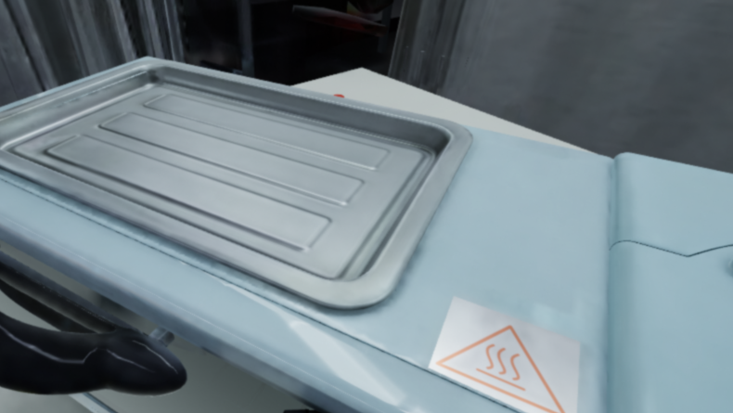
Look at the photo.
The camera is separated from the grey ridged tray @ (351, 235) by 7 in.
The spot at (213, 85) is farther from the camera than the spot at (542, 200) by 3 in.
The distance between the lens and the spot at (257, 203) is 7 in.
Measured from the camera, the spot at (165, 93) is 10 in away.
